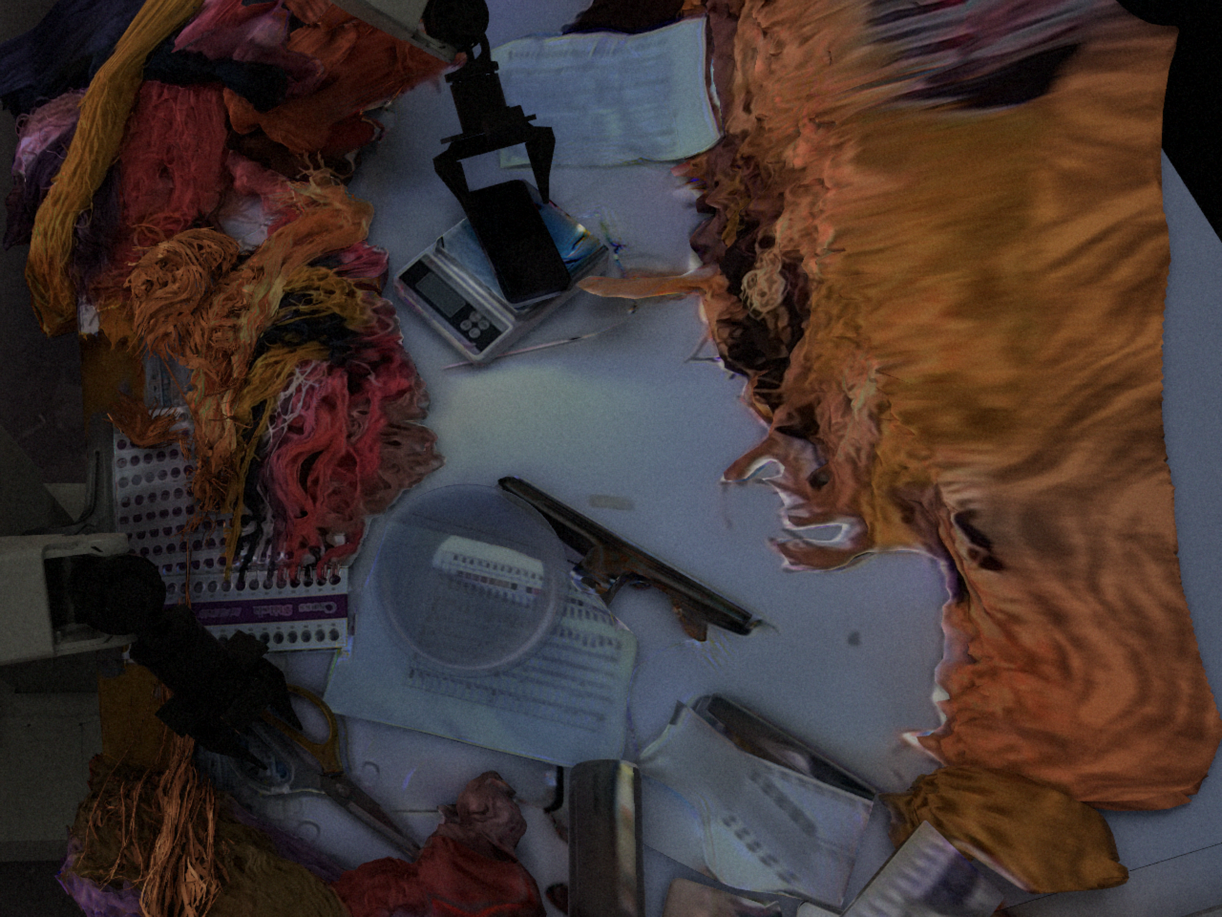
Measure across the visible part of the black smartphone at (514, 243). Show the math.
Real span ≈ 8.3 cm
Edges: (485, 257), (546, 229)
Apparent span = √((546 - 485)² + (257 - 229)²) = 67 px
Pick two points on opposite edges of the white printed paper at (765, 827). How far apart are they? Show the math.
Real span ≈ 22.1 cm
Edges: (643, 750), (849, 880)
Apparent span = √((849 - 643)² + (880 - 750)²) = 244 px
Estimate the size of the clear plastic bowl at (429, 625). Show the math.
Real span ≈ 20.3 cm
Edges: (399, 510), (539, 650)
Apparent span = √((539 - 399)² + (650 - 510)²) = 198 px
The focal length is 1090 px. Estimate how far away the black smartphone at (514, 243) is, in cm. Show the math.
Distance from the camera = focal length · real span / apparent span = 1090 · 8.3 / 67 = 135.0 cm
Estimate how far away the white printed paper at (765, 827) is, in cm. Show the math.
Distance from the camera = focal length · real span / apparent span = 1090 · 22.1 / 244 = 98.7 cm
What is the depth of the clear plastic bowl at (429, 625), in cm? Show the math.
Distance from the camera = focal length · real span / apparent span = 1090 · 20.3 / 198 = 111.8 cm
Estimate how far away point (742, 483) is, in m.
1.212
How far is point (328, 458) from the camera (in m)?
1.145
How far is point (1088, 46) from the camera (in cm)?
153.2
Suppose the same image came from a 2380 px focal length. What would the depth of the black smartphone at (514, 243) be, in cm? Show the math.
Distance from the camera = focal length · real span / apparent span = 2380 · 8.3 / 67 = 294.8 cm
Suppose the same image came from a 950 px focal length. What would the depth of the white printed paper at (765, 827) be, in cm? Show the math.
Distance from the camera = focal length · real span / apparent span = 950 · 22.1 / 244 = 86.0 cm
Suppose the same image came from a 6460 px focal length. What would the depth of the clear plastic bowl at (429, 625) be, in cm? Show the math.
Distance from the camera = focal length · real span / apparent span = 6460 · 20.3 / 198 = 662.3 cm
